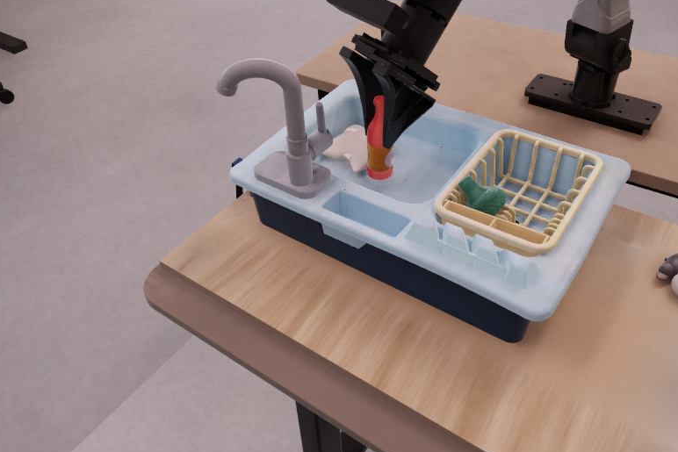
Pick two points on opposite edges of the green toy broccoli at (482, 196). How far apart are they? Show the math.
Physical span: about 5.0 cm
Edge pixels: (460, 187), (504, 205)
Span in the image = sqrt((504 - 460)^2 + (205 - 187)^2) = 48 px
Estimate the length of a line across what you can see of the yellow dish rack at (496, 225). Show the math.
Physical span: about 13.1 cm
Edge pixels: (463, 168), (576, 212)
Span in the image = sqrt((576 - 463)^2 + (212 - 168)^2) = 121 px
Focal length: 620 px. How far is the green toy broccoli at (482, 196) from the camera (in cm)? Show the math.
Distance from the camera = focal length * physical span / span in the image = 620 * 5.0 / 48 = 64.6 cm
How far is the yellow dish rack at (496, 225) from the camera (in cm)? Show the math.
Distance from the camera = focal length * physical span / span in the image = 620 * 13.1 / 121 = 67.1 cm
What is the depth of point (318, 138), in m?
0.700
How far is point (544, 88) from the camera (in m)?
1.028
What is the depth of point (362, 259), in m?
0.694
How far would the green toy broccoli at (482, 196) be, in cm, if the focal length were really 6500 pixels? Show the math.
Distance from the camera = focal length * physical span / span in the image = 6500 * 5.0 / 48 = 677.1 cm
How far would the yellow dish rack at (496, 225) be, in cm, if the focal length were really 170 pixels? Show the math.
Distance from the camera = focal length * physical span / span in the image = 170 * 13.1 / 121 = 18.4 cm
